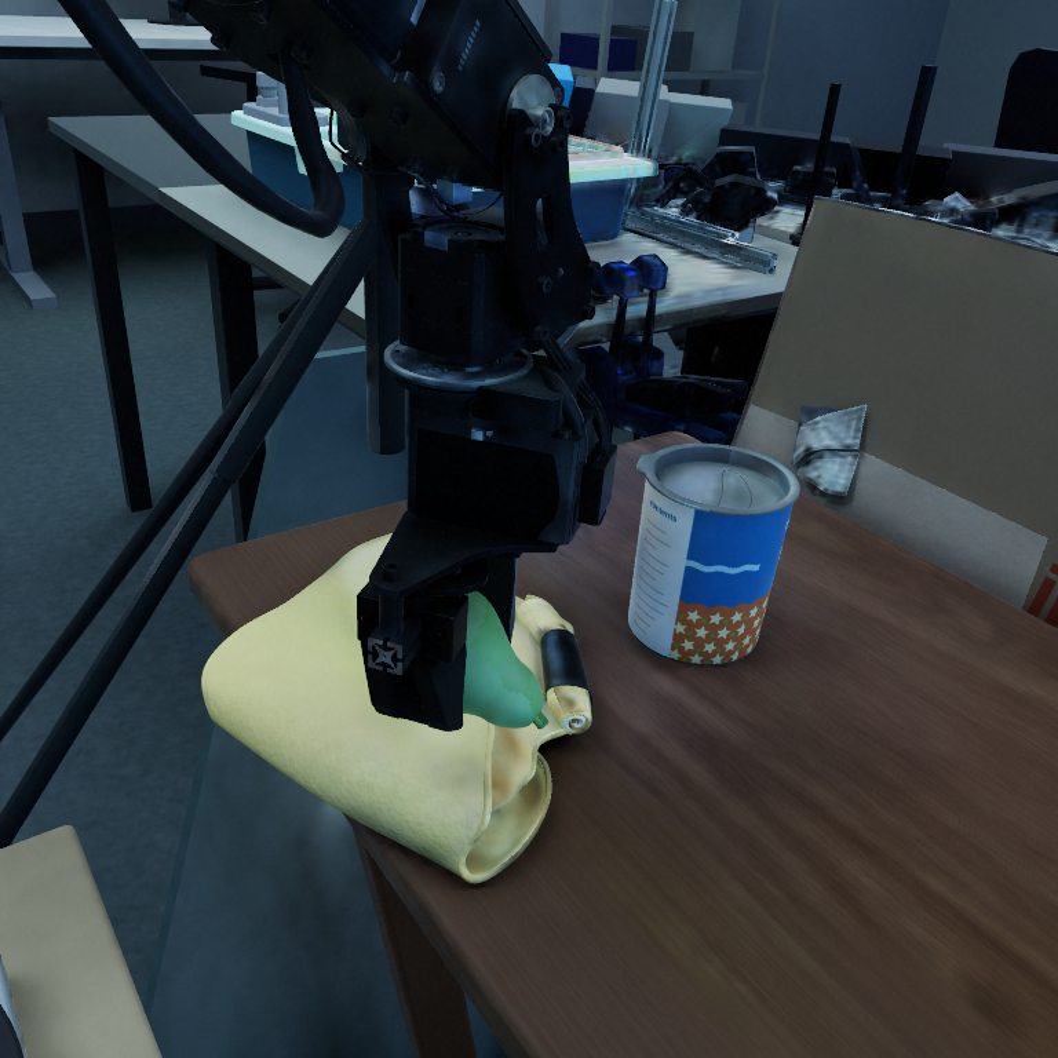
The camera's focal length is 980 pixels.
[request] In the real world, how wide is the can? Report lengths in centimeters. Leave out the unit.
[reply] 6.1
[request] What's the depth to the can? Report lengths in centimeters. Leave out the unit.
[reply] 39.7
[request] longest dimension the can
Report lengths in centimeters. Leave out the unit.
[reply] 10.0
